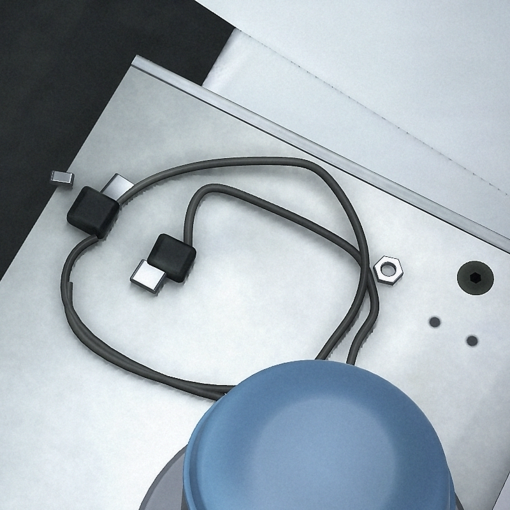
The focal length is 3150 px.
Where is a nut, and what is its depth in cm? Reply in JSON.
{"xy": [393, 278], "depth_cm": 148.5}
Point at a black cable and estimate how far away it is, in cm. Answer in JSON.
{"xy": [94, 218], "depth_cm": 148.8}
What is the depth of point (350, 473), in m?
1.288
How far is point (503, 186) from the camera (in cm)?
172.1
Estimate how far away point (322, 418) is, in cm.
129.9
